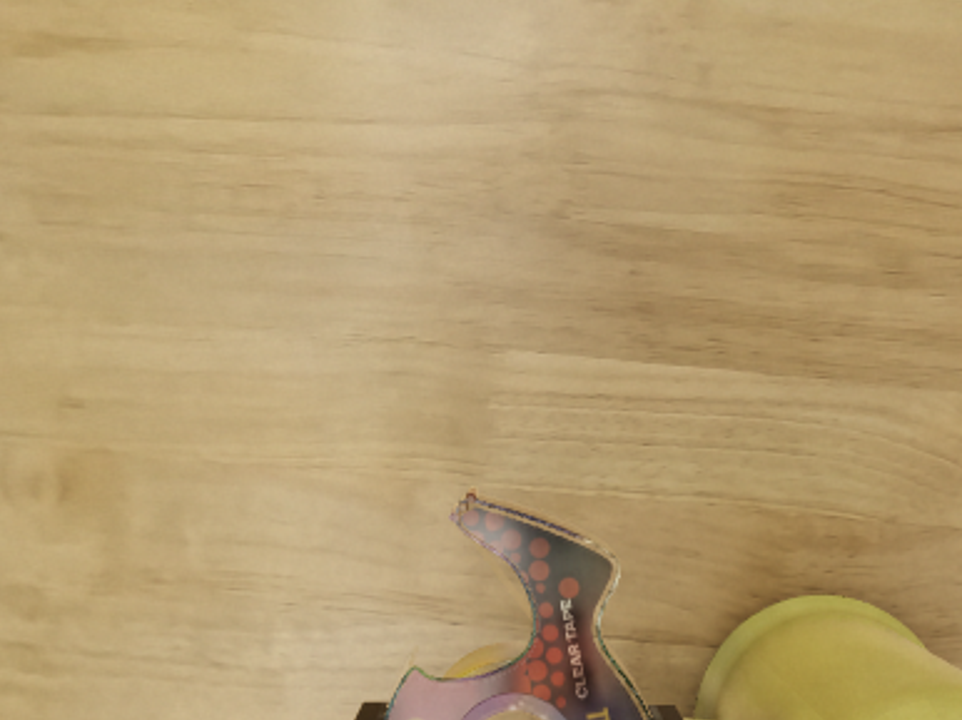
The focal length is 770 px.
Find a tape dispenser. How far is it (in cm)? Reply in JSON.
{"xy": [581, 683], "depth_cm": 17.3}
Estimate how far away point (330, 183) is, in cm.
28.6
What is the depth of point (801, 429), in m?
0.286
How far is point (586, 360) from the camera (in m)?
0.285
